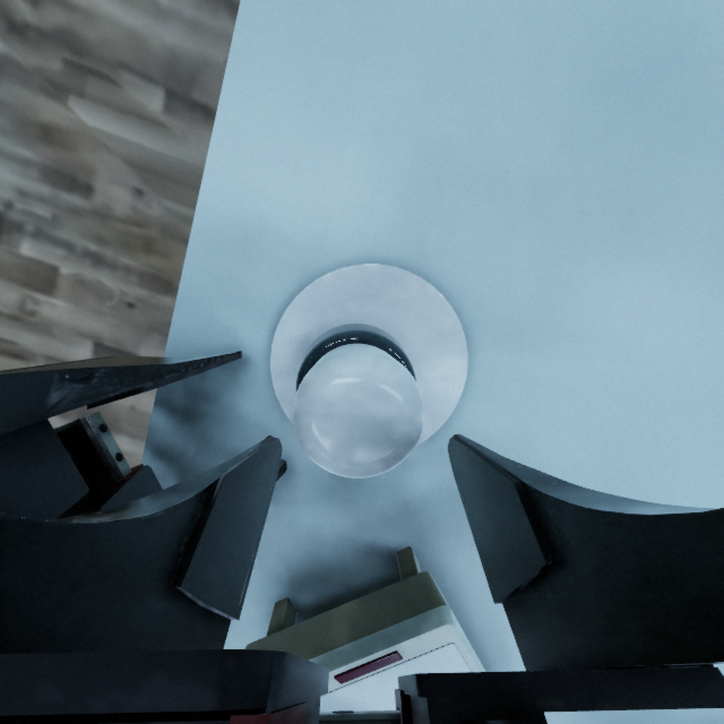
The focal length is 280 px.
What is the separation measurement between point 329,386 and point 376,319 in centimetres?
9.5

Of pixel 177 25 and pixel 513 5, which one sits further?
pixel 177 25

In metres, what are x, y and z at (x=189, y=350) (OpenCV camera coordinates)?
(-0.118, -0.008, 0.189)

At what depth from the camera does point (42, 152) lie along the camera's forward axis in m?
0.80

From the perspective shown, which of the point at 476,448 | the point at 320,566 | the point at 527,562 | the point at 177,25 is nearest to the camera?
the point at 527,562

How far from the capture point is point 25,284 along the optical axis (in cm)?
86.3

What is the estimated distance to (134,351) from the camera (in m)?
0.92

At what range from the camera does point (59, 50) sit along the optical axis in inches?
29.91

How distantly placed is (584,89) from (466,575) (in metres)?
0.36

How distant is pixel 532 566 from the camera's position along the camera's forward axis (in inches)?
2.94

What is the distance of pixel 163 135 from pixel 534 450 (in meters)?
1.18

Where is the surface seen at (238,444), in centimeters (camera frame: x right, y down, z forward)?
(-9.1, 6.0, 20.3)

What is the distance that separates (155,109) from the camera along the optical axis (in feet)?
2.61

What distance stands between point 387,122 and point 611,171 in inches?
5.90

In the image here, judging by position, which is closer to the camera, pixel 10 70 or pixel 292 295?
pixel 292 295

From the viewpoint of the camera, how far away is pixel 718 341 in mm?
205

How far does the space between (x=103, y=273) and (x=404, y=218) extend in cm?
110.1

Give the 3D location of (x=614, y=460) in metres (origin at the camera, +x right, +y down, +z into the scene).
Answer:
(0.202, 0.079, 0.220)

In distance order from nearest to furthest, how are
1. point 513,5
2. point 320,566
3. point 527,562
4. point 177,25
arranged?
point 527,562 → point 513,5 → point 320,566 → point 177,25

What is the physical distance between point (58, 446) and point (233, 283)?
0.12 m

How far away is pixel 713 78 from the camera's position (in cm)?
17.3

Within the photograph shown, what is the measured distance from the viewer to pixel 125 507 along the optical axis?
67mm
